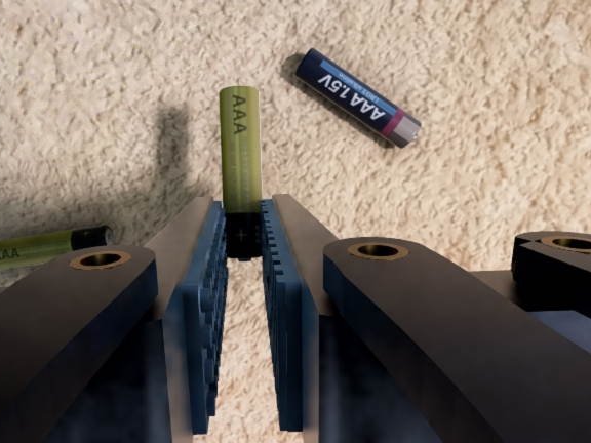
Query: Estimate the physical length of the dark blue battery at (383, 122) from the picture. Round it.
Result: I'd put the dark blue battery at (383, 122) at 4 centimeters.
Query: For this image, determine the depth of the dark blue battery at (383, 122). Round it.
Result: Close to 14 centimeters.
